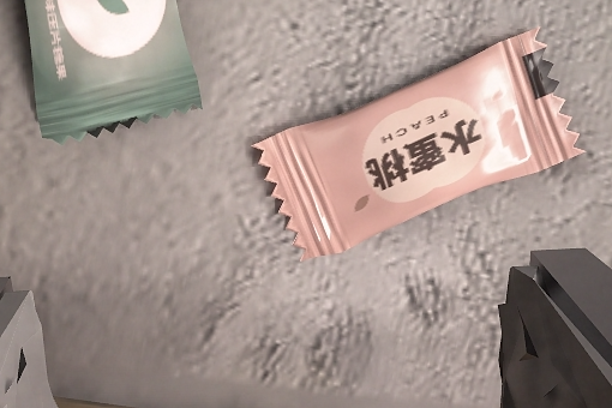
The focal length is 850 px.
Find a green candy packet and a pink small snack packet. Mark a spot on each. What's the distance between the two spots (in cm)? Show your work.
Green candy packet: pixel (121, 75), depth ≈ 14.1 cm
Pink small snack packet: pixel (355, 175), depth ≈ 14.2 cm
Offset across the image ≈ 4.2 cm
Depth offset = 14.2 - 14.1 = 0.1 cm
Straight-line distance = √(offset across the image² + depth offset²) = √(4.2² + 0.1²) = 4.2 cm
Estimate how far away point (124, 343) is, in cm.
15.2
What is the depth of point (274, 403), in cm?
15.3
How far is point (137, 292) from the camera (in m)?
0.150
